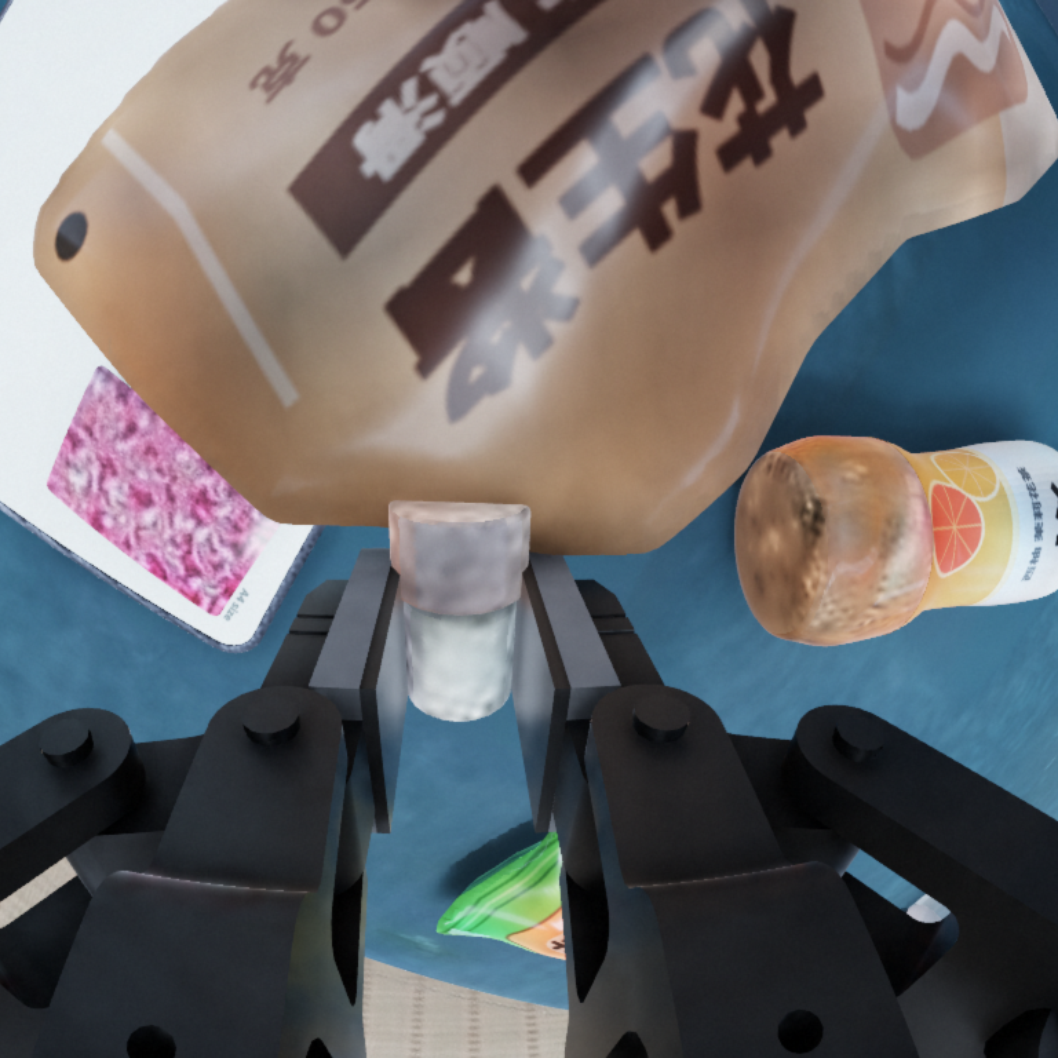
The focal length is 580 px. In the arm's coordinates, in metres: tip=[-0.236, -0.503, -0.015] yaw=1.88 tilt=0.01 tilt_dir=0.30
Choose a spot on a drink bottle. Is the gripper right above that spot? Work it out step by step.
Drink bottle: pixel (867, 524)
Where the gripper would land: (460, 609)
Offset right in the picture ≈ 0.110 m
Offset up in the picture ≈ -0.003 m
Picture right, in the arm's axes = (cos(yaw), sin(yaw)) = (cos(1.88), sin(1.88)) = (-0.304, 0.953)
Picture up, in the arm's axes = (-sin(yaw), cos(yaw)) = (-0.953, -0.304)
Move = offset right * picture right + offset up * picture up = 0.110 * (-0.304, 0.953) + (-0.003) * (-0.953, -0.304) = (-0.031, 0.106) m
New position = tip + move = (-0.236, -0.503) + (-0.031, 0.106) = (-0.267, -0.397) m
Length of the move = sqrt((-0.031)^2 + 0.106^2) = 0.110 m
Lined up (within 0.02 m)? 0.110 >= 0.02, so no
